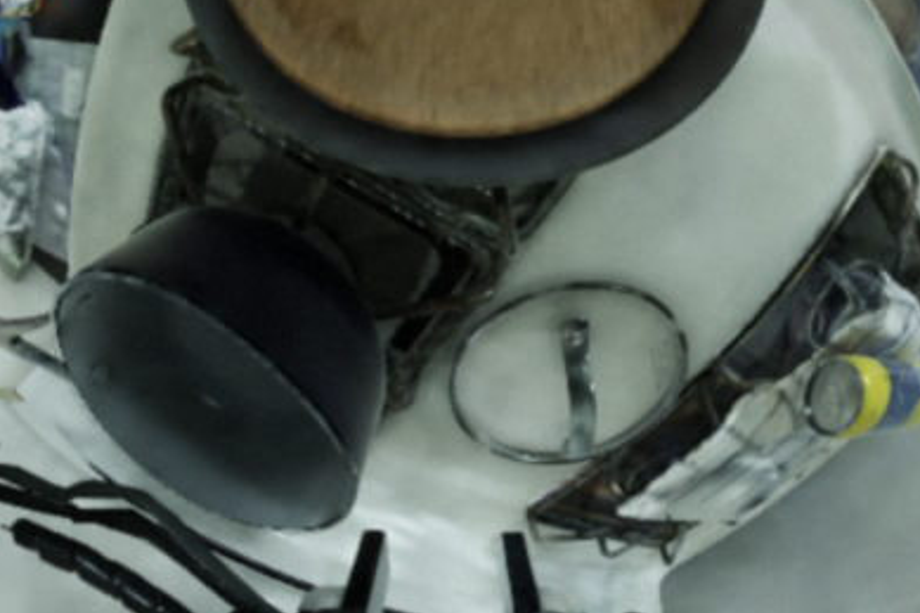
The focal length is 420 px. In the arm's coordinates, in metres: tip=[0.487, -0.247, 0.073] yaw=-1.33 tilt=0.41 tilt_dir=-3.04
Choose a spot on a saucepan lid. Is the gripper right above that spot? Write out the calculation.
Saucepan lid: pixel (597, 370)
Spot straight below the gripper: (461, 315)
Gap right in the image ≈ 0.084 m
Gap up in the image ≈ -0.030 m
Image right, in the arm's axes = (cos(yaw), sin(yaw)) = (cos(-1.33), sin(-1.33)) = (0.238, -0.971)
Image up, in the arm's axes = (-sin(yaw), cos(yaw)) = (0.971, 0.238)
Move = gap right × image right + gap up × image up = 0.084 × (0.238, -0.971) + (-0.030) × (0.971, 0.238) = (-0.009, -0.089) m
New position = tip + move = (0.487, -0.247) + (-0.009, -0.089) = (0.478, -0.336) m
Distance to move = √((-0.009)² + (-0.089)²) = 0.089 m
Lined up (within 0.02 m)? 0.089 ≥ 0.02, so no
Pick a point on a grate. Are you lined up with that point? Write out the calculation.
Grate: pixel (464, 301)
Spot straight below the gripper: (461, 315)
Gap right in the image ≈ 0.002 m
Gap up in the image ≈ 0.029 m
Image right, in the arm's axes = (cos(yaw), sin(yaw)) = (cos(-1.33), sin(-1.33)) = (0.238, -0.971)
Image up, in the arm's axes = (-sin(yaw), cos(yaw)) = (0.971, 0.238)
Move = gap right × image right + gap up × image up = 0.002 × (0.238, -0.971) + 0.029 × (0.971, 0.238) = (0.029, 0.005) m
New position = tip + move = (0.487, -0.247) + (0.029, 0.005) = (0.516, -0.242) m
Distance to move = √(0.029² + 0.005²) = 0.029 m
Lined up (within 0.02 m)? 0.029 ≥ 0.02, so no
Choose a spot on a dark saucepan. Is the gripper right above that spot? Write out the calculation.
Dark saucepan: pixel (197, 294)
Spot straight below the gripper: (461, 315)
Gap right in the image ≈ -0.081 m
Gap up in the image ≈ 0.077 m
Image right, in the arm's axes = (cos(yaw), sin(yaw)) = (cos(-1.33), sin(-1.33)) = (0.238, -0.971)
Image up, in the arm's axes = (-sin(yaw), cos(yaw)) = (0.971, 0.238)
Move = gap right × image right + gap up × image up = -0.081 × (0.238, -0.971) + 0.077 × (0.971, 0.238) = (0.055, 0.097) m
New position = tip + move = (0.487, -0.247) + (0.055, 0.097) = (0.542, -0.150) m
Distance to move = √(0.055² + 0.097²) = 0.112 m
Lined up (within 0.02 m)? 0.112 ≥ 0.02, so no
